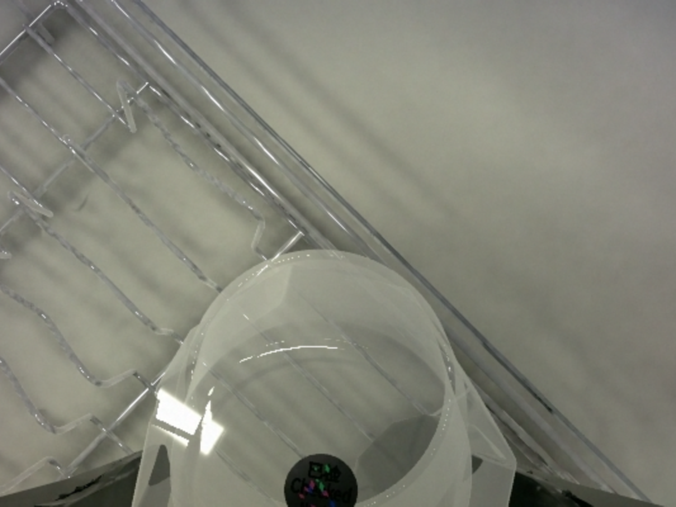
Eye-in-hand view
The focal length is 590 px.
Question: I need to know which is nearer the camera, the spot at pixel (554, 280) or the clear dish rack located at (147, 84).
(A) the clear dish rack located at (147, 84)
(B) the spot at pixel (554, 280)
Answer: A

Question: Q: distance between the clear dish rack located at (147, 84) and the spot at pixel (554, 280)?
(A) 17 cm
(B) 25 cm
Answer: B

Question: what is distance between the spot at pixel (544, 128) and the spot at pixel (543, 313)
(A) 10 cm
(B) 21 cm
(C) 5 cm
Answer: A

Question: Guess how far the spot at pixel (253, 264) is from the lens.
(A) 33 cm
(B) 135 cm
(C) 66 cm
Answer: A

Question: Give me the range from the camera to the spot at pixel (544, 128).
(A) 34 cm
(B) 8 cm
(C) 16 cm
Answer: A

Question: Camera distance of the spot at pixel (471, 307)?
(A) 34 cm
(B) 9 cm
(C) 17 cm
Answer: A

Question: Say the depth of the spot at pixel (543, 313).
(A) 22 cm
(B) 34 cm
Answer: B

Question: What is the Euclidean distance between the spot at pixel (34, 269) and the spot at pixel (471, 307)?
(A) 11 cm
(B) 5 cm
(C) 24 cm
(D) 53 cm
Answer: C

